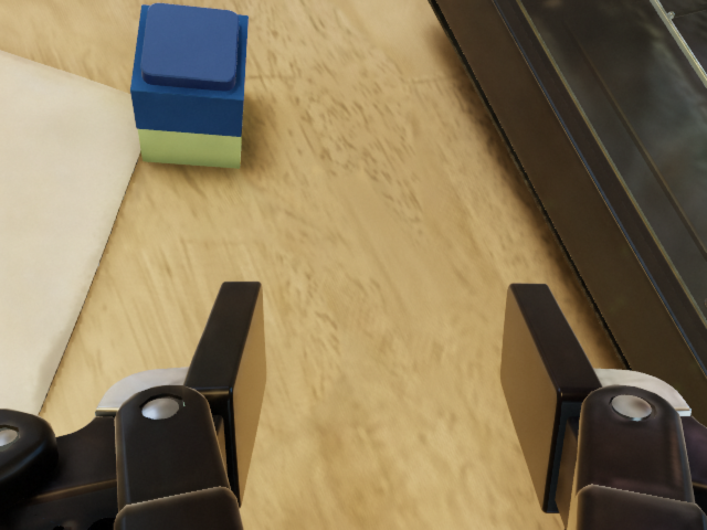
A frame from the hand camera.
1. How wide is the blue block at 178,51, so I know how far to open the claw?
3.2 cm.
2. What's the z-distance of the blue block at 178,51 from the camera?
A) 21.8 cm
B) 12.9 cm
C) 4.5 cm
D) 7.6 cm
A
